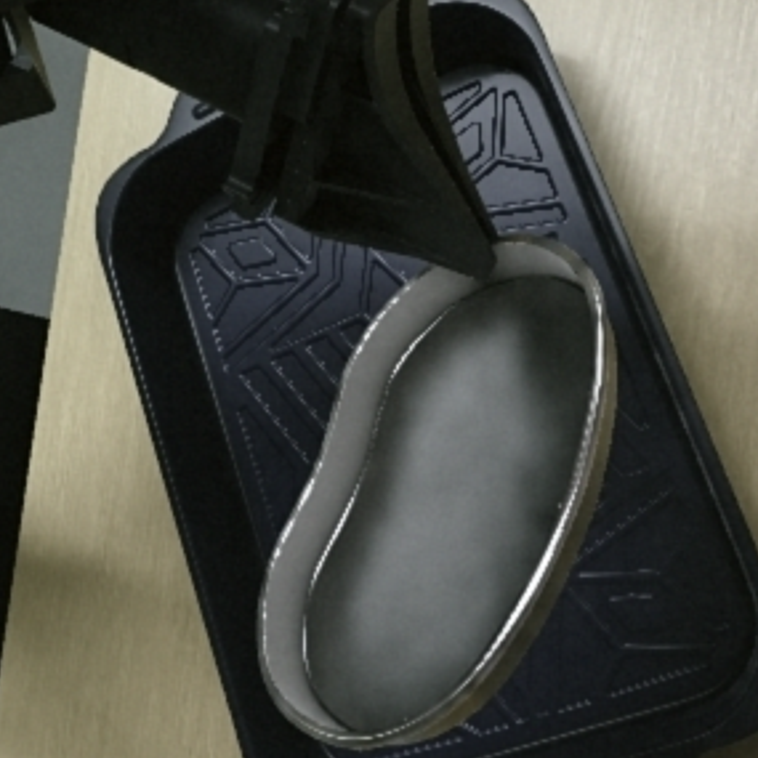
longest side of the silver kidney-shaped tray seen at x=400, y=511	195 mm
